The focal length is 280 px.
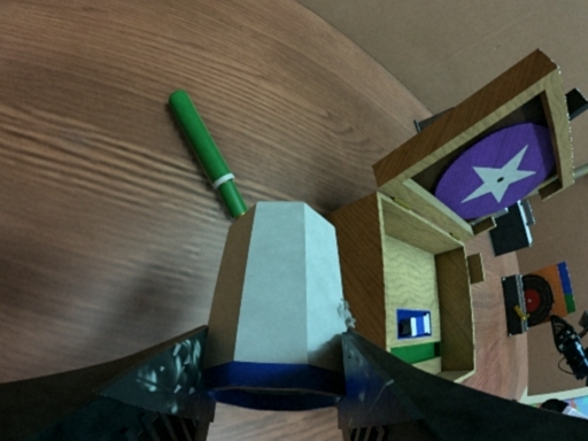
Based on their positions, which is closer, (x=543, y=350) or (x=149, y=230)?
(x=149, y=230)

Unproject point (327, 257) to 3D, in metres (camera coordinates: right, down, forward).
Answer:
(0.009, 0.010, 0.075)

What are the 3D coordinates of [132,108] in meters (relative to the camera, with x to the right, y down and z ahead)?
(-0.107, -0.074, 0.154)

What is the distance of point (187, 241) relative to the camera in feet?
0.506

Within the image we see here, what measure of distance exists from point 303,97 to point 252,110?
0.078 meters

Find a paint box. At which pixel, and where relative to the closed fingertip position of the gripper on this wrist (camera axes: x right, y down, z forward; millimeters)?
[405, 281], offset (116, 26, 188)

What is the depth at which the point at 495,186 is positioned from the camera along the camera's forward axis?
21.6 centimetres

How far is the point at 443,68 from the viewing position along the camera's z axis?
469mm

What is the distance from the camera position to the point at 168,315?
134mm

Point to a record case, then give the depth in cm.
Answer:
(511, 307), 55.2 cm

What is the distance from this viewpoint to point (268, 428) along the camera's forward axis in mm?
142

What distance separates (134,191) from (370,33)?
1.593 ft

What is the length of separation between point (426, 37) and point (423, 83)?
12.2 centimetres

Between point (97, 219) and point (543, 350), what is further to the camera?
point (543, 350)

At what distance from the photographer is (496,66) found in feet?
1.409

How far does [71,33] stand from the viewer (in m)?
0.131

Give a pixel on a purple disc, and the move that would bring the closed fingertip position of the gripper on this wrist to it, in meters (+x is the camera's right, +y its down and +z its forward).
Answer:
(486, 180), offset (0.178, -0.070, 0.138)

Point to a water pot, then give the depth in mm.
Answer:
(295, 278), 63 mm

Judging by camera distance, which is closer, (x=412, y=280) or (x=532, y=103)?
(x=532, y=103)

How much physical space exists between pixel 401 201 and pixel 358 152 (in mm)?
113

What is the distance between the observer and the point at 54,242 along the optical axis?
10.6cm

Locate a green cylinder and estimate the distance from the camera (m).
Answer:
(209,165), 0.166 m
